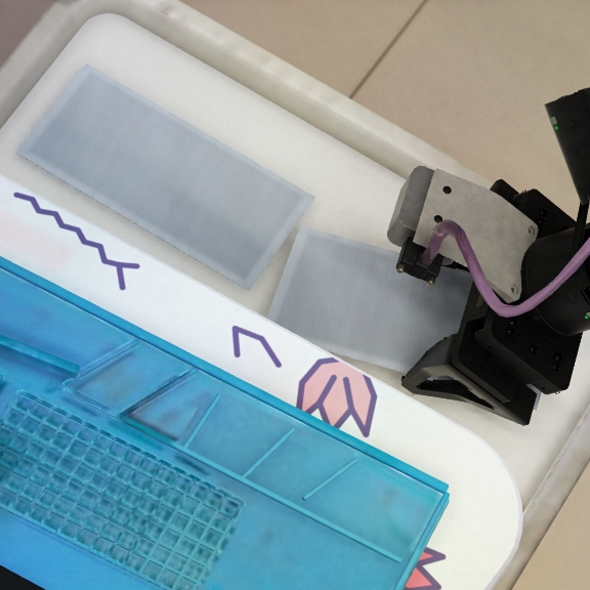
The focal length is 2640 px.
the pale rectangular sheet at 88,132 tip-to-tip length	0.17 meters.
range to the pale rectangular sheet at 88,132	1.61 meters.
